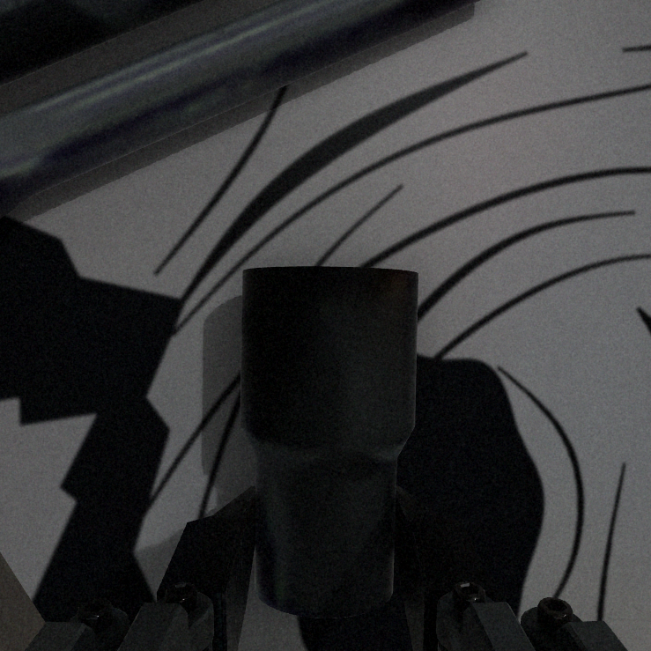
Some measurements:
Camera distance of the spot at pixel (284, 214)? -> Approximately 19 cm.
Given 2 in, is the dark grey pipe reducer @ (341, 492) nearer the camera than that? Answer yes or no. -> No.
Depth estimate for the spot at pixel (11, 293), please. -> Approximately 17 cm.
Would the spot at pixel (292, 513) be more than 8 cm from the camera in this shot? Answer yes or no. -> Yes.
